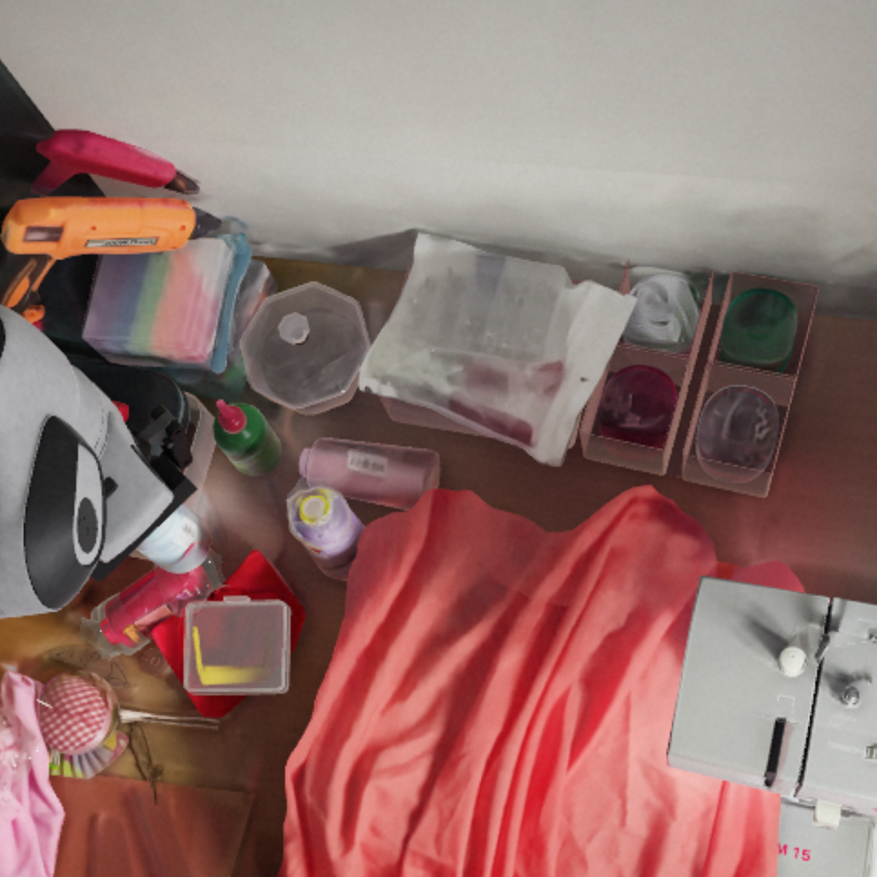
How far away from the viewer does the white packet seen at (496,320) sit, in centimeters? 116.3
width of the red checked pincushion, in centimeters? 7.0
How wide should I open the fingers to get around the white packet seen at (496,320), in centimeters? 18.3
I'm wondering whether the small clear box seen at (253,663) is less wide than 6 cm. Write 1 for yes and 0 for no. 0
